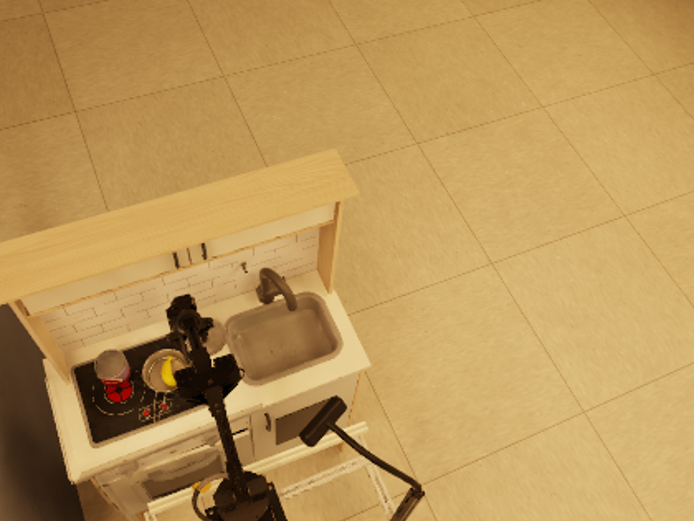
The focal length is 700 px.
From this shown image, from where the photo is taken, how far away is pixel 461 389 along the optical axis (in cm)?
229.3

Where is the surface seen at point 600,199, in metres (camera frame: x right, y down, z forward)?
(1.005, -0.242, 2.764)

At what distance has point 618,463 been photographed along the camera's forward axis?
2202 mm

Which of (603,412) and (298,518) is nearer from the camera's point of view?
(298,518)

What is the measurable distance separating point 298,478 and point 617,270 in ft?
4.575

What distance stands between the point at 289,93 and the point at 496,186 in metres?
0.936

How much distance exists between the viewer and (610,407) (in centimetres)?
230.1

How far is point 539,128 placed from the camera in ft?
9.646

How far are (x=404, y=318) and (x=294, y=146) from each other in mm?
848

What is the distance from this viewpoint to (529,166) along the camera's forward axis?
282.5cm

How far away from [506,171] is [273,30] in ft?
3.983

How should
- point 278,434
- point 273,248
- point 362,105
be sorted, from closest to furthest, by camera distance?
point 273,248 < point 278,434 < point 362,105

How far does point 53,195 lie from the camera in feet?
8.413

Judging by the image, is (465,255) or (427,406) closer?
(427,406)

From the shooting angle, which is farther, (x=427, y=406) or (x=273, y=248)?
(x=427, y=406)

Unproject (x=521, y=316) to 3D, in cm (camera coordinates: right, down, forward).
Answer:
(61.3, 19.7, 245.5)

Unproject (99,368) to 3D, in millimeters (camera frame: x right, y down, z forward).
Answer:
(-516, 224, 1469)

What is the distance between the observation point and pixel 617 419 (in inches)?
89.81

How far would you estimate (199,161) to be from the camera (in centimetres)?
270.2

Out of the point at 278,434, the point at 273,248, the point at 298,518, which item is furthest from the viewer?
the point at 298,518

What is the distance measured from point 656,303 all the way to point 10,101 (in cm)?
258.5

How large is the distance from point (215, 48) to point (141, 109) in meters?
0.457

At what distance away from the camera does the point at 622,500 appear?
2.143 metres
